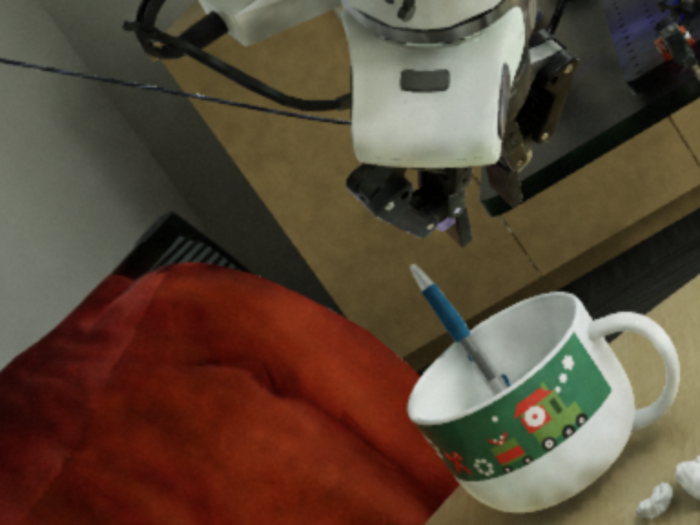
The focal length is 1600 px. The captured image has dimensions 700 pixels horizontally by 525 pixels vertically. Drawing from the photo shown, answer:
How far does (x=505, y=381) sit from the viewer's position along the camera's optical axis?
0.97m

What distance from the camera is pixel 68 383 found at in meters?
1.07

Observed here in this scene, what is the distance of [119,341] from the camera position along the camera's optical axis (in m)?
1.09

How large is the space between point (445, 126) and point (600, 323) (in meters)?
0.26

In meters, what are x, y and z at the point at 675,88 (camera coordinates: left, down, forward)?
(-0.245, -0.131, 1.189)

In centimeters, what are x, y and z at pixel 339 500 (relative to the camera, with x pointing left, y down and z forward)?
(0.6, 15.3, 104.2)

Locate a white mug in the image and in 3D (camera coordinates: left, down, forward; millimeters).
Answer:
(580,403), at (-128, 78, 886)

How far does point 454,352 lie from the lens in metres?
0.98

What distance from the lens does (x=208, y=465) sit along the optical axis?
1043 mm

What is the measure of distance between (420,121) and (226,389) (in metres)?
0.42

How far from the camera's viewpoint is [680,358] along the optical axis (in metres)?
0.99

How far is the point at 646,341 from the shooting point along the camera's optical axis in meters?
1.04

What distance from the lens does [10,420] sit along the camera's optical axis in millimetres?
1054
